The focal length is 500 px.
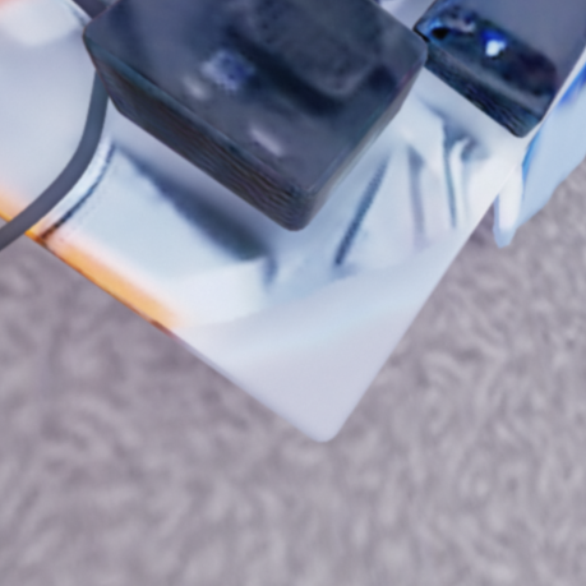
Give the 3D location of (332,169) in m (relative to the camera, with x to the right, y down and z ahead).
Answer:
(0.012, -0.036, 0.139)

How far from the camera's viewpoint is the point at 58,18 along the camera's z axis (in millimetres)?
185

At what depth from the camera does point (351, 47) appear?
0.468ft

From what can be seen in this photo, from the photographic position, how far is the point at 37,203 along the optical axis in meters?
0.154

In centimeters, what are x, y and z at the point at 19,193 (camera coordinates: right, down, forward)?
(-7.8, -3.3, 17.6)

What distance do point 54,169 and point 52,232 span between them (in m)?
0.021

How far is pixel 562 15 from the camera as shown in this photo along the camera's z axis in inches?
7.03

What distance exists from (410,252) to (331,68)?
0.075 meters

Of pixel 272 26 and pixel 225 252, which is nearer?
pixel 272 26

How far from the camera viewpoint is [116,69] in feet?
0.465

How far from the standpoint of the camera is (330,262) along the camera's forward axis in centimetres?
18.2

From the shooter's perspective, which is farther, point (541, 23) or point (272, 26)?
point (541, 23)

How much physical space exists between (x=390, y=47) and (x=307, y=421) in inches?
4.88

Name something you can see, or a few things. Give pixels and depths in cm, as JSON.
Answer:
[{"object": "black power adapter", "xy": [268, 125], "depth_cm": 13.7}]

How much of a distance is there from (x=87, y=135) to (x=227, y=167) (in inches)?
1.56

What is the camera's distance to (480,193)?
19.1 centimetres

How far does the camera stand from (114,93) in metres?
0.160

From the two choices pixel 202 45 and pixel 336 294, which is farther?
pixel 336 294
